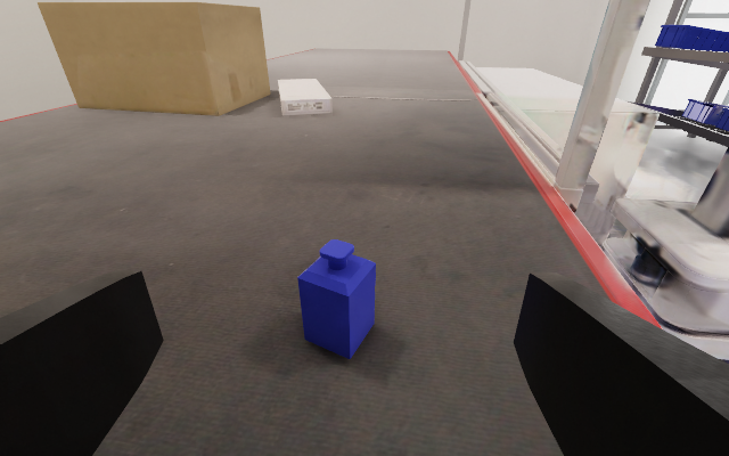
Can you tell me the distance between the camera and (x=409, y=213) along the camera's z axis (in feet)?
1.658

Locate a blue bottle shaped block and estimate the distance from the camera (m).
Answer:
(329, 288), 0.256 m

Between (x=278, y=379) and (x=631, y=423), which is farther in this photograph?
(x=278, y=379)

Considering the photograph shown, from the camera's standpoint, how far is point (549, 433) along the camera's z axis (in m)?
0.236

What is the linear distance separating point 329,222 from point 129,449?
0.314 m

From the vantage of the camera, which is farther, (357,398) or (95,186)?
(95,186)

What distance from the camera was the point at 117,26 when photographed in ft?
3.097

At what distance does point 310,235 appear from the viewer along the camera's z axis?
45.2 cm

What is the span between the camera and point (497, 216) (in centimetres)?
50.1

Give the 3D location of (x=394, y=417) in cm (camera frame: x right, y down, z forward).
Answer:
(2.1, 13.3, 24.4)

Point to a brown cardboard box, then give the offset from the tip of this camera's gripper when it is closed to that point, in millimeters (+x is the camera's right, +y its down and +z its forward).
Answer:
(202, 51), offset (-428, -491, 851)

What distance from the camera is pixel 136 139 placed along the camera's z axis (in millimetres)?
811

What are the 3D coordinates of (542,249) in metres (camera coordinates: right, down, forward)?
(0.219, 0.026, 0.428)

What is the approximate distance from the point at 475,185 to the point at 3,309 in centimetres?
61.5

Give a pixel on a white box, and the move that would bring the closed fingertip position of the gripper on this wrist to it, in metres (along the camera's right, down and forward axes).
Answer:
[318, 100], offset (-0.129, -0.393, 0.941)

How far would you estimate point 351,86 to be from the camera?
1509 mm

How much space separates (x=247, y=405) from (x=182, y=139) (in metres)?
0.737

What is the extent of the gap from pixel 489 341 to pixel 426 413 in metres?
0.092

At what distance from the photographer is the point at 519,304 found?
343 millimetres
